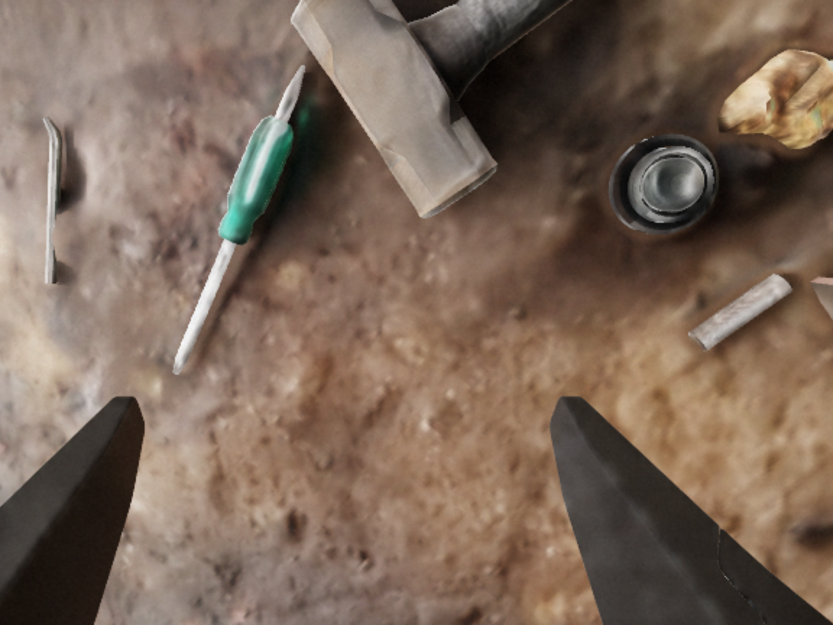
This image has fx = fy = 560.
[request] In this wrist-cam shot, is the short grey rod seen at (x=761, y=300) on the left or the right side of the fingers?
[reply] Right, that's it.
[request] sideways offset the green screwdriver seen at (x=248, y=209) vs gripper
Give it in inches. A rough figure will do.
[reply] 2 inches to the left, more or less.
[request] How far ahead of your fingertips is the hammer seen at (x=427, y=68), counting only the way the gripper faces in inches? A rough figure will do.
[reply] 6 inches along the approach axis.
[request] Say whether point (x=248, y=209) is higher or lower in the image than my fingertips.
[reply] In the image, point (x=248, y=209) appears higher than the fingertips.
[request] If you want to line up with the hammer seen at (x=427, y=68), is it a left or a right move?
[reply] Confirmed: right.
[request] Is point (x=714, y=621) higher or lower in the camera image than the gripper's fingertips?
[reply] In the camera image, point (x=714, y=621) appears lower than the gripper's fingertips.
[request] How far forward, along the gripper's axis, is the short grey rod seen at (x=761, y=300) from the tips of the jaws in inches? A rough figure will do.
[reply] Around 4 inches forward.
